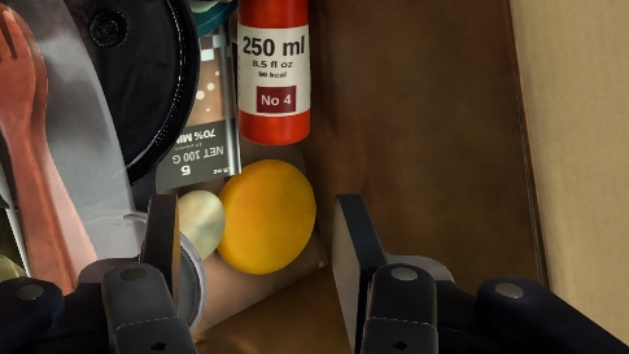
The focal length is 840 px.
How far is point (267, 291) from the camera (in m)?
0.44
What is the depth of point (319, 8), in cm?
36.6
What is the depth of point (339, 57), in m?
0.37
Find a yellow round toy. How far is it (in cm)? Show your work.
Pixel: (253, 209)
Edge pixels: (265, 273), (268, 159)
Size in pixels = sqrt((268 - 265)**2 + (273 - 159)**2) = 114 px
Actual size ~ 5.9 cm
Distance = focal length * actual size / size in pixels = 840 * 5.9 / 114 = 43.5 cm
